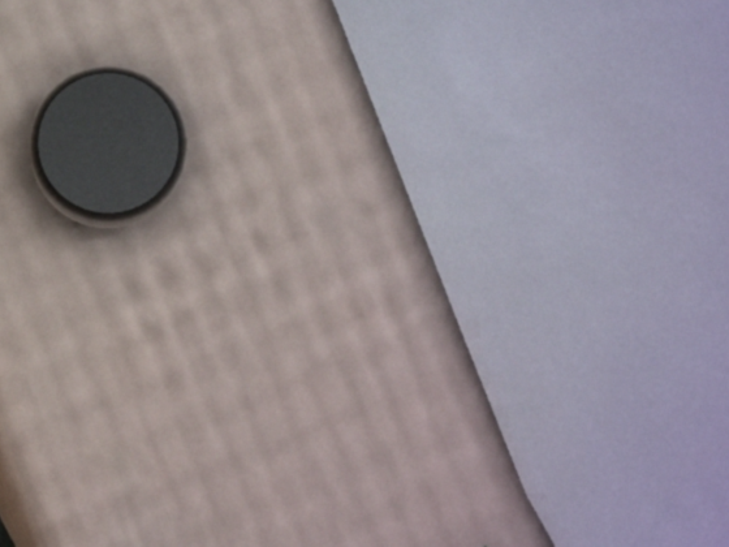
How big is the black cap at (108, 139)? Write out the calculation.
Physical size ≈ 3.7 cm
Edges: (108, 65), (108, 227)
Size in the image = 227 - 65 = 162 px
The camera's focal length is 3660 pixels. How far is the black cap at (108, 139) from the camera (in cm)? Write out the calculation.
Distance = focal length × physical size / size in the image = 3660 × 3.7 / 162 = 83.6 cm
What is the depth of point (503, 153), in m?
0.850
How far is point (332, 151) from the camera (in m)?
0.856
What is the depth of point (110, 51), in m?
0.858
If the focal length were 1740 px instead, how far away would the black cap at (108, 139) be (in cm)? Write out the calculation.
Distance = focal length × physical size / size in the image = 1740 × 3.7 / 162 = 39.7 cm
